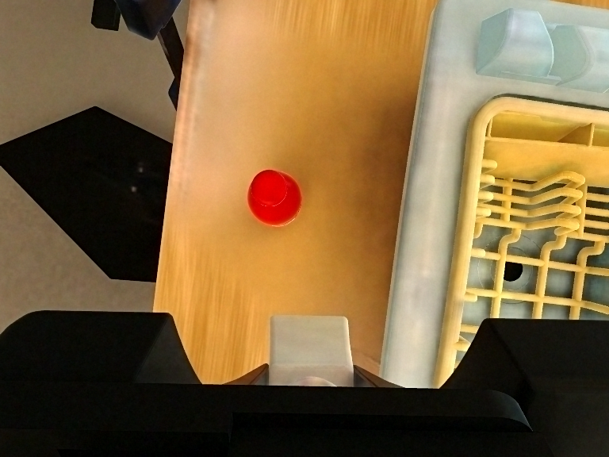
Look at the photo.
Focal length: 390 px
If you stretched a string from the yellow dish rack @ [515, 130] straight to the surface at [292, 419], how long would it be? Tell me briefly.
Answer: 24.0 centimeters or so.
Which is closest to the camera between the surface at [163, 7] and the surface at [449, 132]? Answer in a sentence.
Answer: It's the surface at [449, 132].
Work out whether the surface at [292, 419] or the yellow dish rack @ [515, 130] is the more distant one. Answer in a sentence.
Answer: The yellow dish rack @ [515, 130] is further.
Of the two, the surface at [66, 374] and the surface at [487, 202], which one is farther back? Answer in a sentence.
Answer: I think the surface at [487, 202].
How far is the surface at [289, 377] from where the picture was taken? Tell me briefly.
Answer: Roughly 13.5 centimeters from the viewpoint.
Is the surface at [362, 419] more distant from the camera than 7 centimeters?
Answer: Nope.
